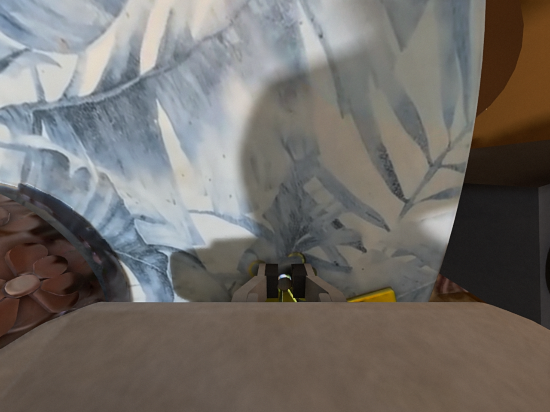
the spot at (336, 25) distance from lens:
0.092 m.
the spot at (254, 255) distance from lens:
0.123 m.
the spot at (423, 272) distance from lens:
0.126 m.
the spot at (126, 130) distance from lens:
0.105 m.
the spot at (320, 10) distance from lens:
0.091 m.
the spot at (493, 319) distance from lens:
0.065 m.
